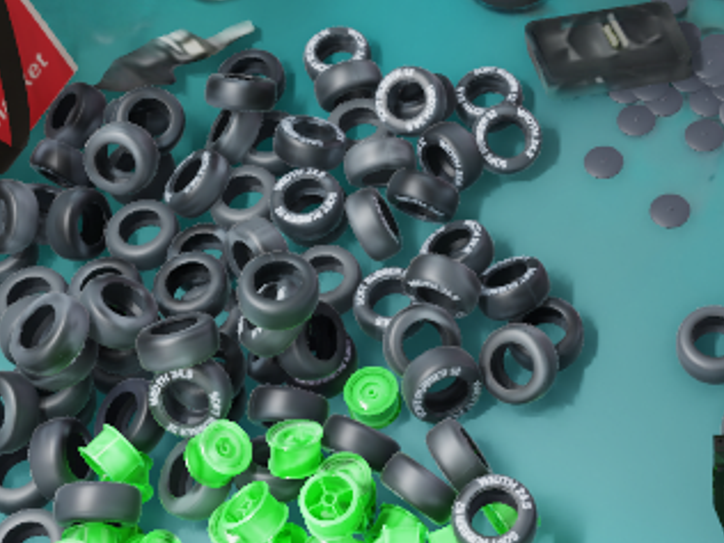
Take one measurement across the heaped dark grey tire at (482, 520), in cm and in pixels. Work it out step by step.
Physical size ≈ 4.9 cm
Edge pixels: (451, 520), (537, 520)
Size in pixels = 537 - 451 = 86 px
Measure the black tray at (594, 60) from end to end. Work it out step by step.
Physical size ≈ 11.3 cm
Edge pixels: (531, 62), (684, 38)
Size in pixels = √((684 - 531)² + (62 - 38)²) = 155 px
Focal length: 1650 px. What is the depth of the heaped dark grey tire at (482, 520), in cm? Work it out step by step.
Depth = focal length × physical size / size in pixels = 1650 × 4.9 / 86 = 94.0 cm
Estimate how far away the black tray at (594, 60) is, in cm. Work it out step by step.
Depth = focal length × physical size / size in pixels = 1650 × 11.3 / 155 = 120.3 cm
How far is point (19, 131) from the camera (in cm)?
108.7
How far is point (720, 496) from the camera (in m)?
0.917
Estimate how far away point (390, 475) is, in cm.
97.4
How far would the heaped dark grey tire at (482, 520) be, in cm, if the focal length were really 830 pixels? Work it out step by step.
Depth = focal length × physical size / size in pixels = 830 × 4.9 / 86 = 47.3 cm
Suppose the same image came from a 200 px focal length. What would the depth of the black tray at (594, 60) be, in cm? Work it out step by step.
Depth = focal length × physical size / size in pixels = 200 × 11.3 / 155 = 14.6 cm
